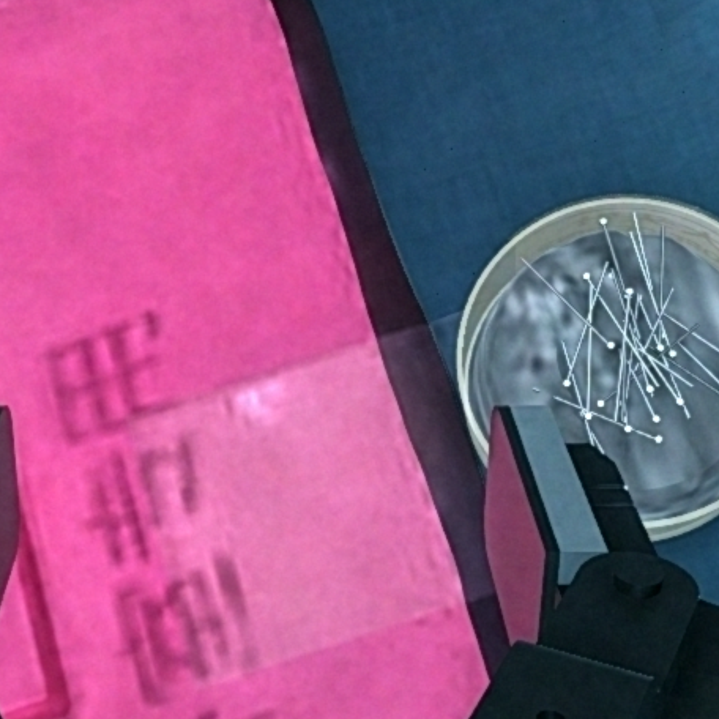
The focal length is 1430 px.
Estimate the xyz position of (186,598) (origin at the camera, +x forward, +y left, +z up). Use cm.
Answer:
(27.0, 3.3, -4.5)

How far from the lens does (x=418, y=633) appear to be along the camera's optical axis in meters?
0.264

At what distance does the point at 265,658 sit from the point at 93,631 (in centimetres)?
3.4

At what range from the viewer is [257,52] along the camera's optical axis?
29.3 centimetres

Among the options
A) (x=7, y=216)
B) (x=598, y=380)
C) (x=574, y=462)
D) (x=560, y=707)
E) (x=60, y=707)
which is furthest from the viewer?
(x=7, y=216)

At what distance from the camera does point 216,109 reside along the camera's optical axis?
0.291 metres

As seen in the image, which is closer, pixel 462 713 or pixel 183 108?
pixel 462 713

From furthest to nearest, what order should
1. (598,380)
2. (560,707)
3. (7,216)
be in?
(7,216) → (598,380) → (560,707)

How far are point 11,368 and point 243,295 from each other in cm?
4.9

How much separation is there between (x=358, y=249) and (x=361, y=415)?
3.3 centimetres

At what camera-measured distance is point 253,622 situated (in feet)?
0.879

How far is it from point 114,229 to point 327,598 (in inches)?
3.37

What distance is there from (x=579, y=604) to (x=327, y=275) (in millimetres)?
148

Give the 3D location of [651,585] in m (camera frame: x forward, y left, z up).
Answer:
(0.142, -0.028, -0.022)

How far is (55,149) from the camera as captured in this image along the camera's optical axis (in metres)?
0.293

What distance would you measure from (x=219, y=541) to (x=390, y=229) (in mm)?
70

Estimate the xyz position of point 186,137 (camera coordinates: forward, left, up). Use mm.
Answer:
(291, 35, 45)

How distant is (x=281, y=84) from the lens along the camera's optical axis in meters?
0.291

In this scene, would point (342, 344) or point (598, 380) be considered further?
point (342, 344)

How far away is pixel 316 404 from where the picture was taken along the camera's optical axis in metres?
0.276

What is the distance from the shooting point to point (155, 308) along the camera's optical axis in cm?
28.3

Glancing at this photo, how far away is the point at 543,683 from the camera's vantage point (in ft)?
0.401

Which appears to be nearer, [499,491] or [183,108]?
[499,491]
